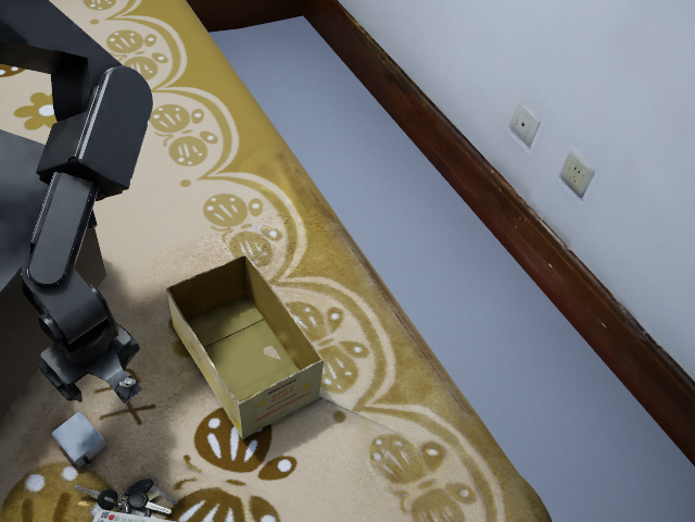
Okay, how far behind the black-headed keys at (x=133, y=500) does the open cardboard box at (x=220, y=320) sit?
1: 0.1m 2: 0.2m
2: 0.2m
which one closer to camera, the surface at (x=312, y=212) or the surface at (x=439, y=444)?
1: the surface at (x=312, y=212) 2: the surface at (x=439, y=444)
2: the surface at (x=439, y=444)
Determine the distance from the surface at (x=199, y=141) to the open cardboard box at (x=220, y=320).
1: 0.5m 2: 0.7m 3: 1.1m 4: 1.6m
1: 0.5m
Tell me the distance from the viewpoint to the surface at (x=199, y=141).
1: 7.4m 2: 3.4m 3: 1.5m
3: 1.5m
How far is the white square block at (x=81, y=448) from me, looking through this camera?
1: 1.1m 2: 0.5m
1: 1.1m
